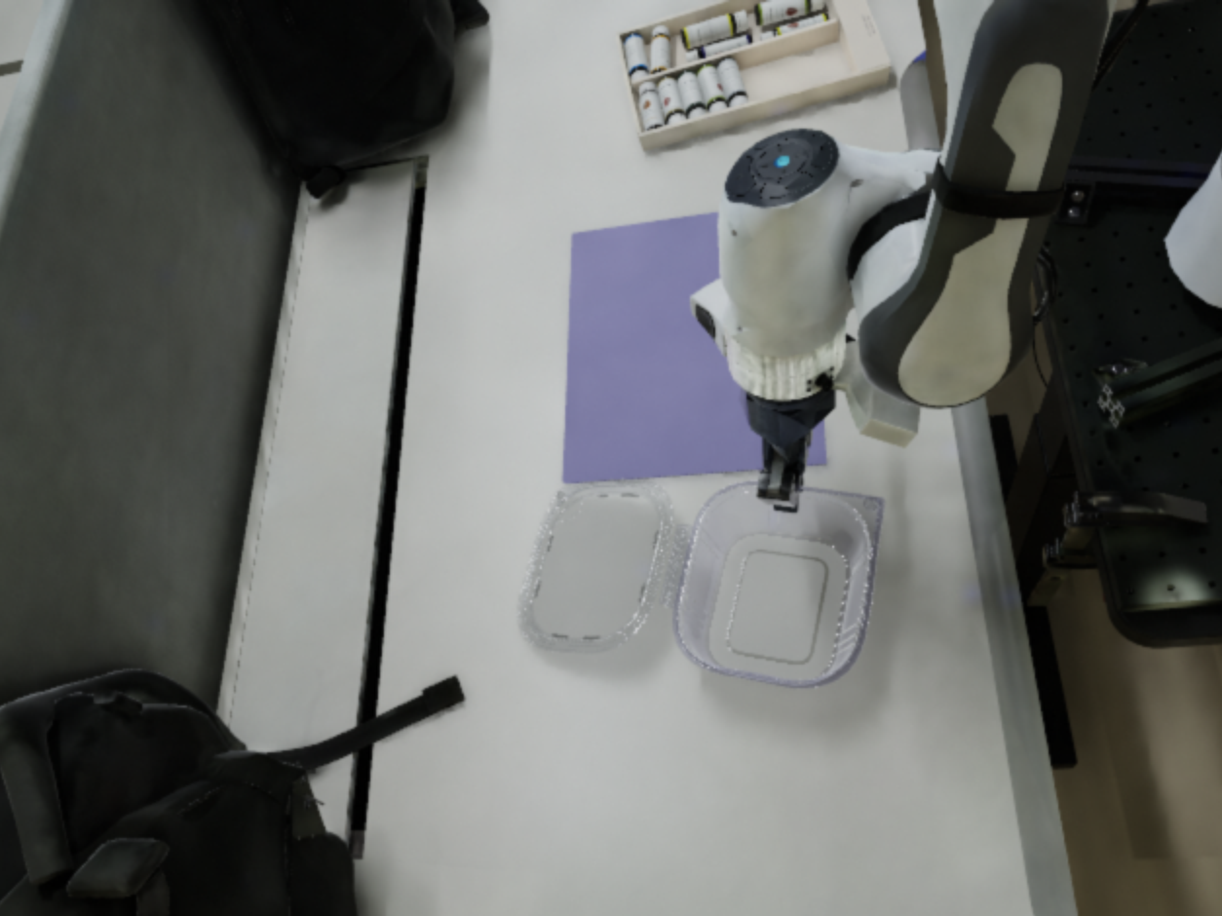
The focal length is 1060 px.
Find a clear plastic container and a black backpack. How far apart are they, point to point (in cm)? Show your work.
Clear plastic container: at (755, 579), depth ≈ 98.0 cm
Black backpack: at (176, 897), depth ≈ 68.5 cm
Offset across the image ≈ 47.4 cm
Depth offset = 98.0 - 68.5 = 29.5 cm
Total distance = sqrt(offset across the image^2 + depth offset^2) = sqrt(47.4^2 + 29.5^2) = 55.8 cm
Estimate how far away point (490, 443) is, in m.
1.116
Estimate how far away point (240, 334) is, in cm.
119.3
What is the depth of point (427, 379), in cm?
117.2
